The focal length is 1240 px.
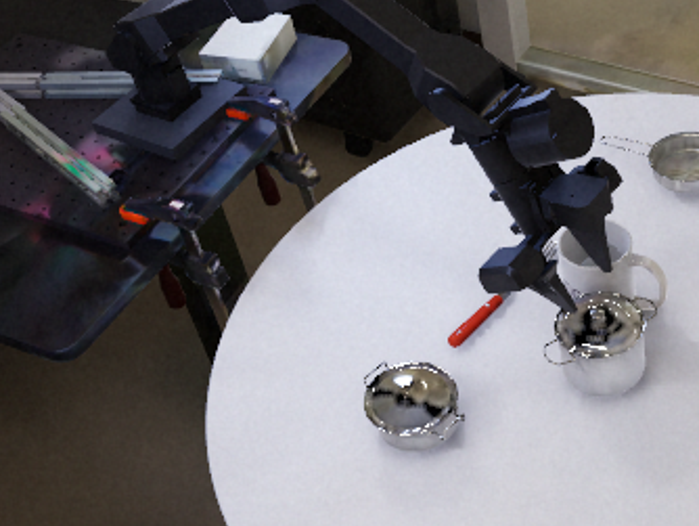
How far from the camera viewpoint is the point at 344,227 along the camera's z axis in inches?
62.19

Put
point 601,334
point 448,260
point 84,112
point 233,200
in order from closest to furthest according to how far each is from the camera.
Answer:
1. point 601,334
2. point 448,260
3. point 84,112
4. point 233,200

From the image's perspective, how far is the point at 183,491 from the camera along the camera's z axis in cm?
227.6

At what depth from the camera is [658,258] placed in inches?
56.26

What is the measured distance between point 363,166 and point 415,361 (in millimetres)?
1566

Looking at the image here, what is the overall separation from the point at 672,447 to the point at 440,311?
0.329m

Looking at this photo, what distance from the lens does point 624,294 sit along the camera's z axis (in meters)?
1.337

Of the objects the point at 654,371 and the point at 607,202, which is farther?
the point at 654,371

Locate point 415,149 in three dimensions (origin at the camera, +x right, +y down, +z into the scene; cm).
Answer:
(8.9, -15.3, 166.7)

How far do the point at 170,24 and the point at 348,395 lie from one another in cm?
46.7

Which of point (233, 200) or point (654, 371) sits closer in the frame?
point (654, 371)

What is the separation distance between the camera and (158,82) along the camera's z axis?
153.9 centimetres

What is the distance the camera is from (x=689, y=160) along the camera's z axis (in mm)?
1542

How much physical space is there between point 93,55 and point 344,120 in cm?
112.1

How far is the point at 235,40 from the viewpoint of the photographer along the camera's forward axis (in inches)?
65.26

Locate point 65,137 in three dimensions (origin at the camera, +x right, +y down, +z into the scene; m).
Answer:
(-0.360, -0.161, 1.619)

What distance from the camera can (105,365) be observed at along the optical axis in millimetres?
2553

